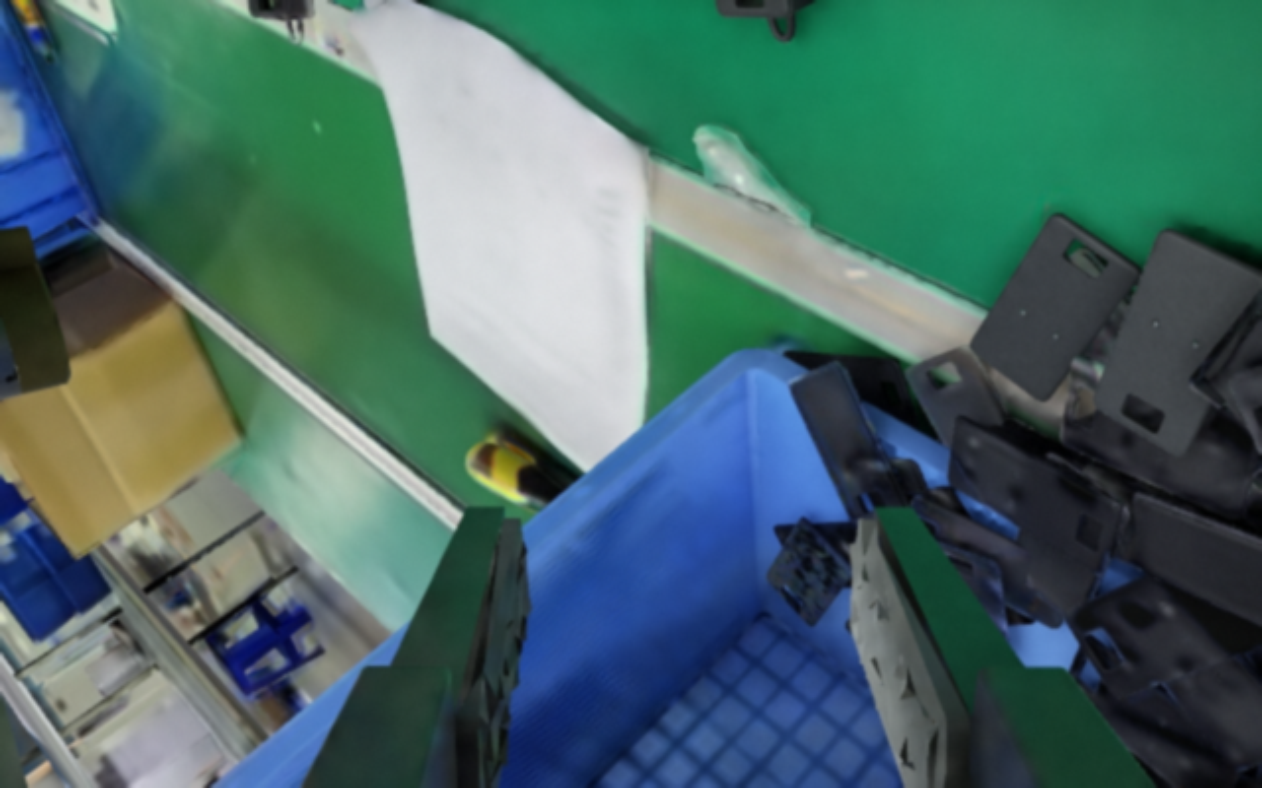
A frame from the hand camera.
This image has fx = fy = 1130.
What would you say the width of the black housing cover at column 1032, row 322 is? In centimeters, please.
3.5 centimetres

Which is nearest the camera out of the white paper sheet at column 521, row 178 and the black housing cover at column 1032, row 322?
the black housing cover

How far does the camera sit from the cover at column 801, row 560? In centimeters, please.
53.7 centimetres

